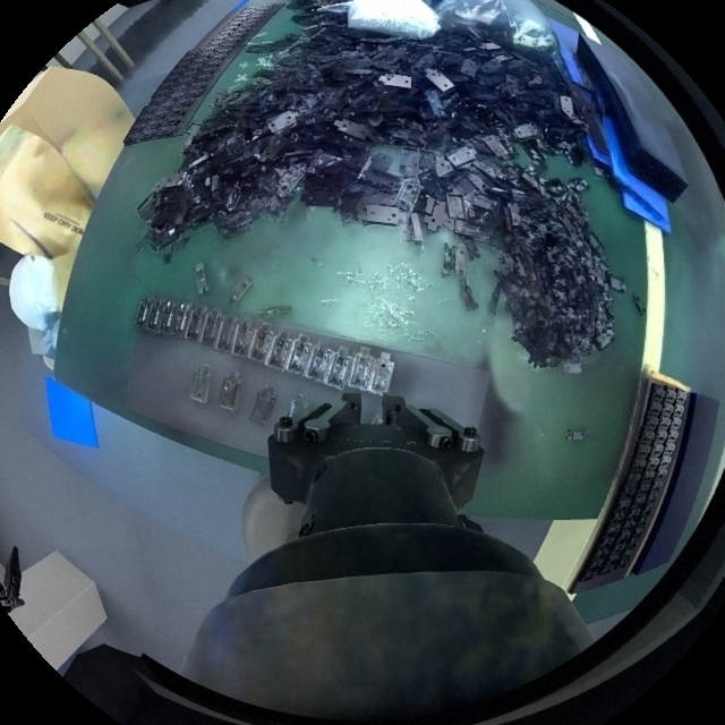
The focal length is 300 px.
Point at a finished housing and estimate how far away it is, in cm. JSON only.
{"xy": [275, 349], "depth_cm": 26.6}
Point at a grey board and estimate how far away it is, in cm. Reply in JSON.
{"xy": [169, 403], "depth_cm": 27.4}
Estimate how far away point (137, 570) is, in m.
0.995
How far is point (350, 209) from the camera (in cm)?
26.6
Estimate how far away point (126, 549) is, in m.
0.993
